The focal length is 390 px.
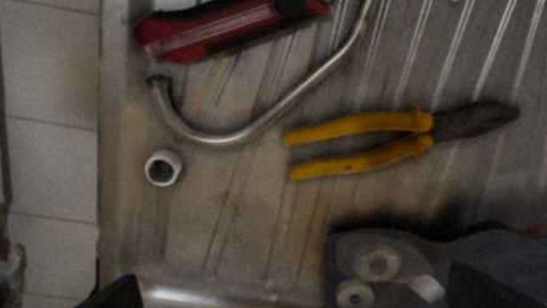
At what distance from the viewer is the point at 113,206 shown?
15.26 inches

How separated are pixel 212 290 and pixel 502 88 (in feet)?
1.19

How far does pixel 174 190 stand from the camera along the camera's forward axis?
15.38 inches

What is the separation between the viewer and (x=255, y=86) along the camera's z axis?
34.9 centimetres

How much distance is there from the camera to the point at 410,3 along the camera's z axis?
12.70 inches

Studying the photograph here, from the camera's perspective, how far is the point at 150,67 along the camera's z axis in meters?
0.34

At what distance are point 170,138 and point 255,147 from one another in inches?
3.20

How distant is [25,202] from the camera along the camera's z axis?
1.36 metres

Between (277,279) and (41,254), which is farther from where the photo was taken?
(41,254)

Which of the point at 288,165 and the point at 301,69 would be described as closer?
the point at 301,69

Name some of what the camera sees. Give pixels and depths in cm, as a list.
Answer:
- yellow handled pliers (473,118): 34.7 cm
- small white ring (165,178): 37.3 cm

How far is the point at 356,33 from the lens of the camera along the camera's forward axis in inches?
12.49

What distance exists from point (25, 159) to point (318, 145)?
1.27 metres

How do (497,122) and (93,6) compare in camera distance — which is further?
(93,6)

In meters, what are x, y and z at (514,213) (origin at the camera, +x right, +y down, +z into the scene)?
(0.251, 0.062, 0.398)

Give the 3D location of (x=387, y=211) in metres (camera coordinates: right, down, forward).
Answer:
(0.118, 0.059, 0.399)

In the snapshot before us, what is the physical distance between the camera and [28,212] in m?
1.38

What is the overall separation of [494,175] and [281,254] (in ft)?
0.76
